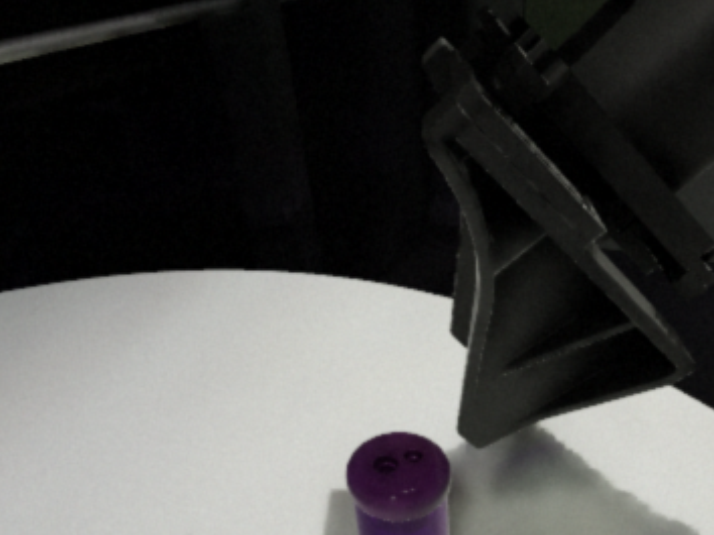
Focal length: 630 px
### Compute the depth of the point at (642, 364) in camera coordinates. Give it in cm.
18.4

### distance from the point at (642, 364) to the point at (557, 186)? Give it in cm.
6.9

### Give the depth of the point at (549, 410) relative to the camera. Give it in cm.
20.2

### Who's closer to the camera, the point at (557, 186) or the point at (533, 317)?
point at (557, 186)

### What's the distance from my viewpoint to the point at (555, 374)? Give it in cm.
19.9

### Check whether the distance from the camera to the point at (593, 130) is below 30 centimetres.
yep

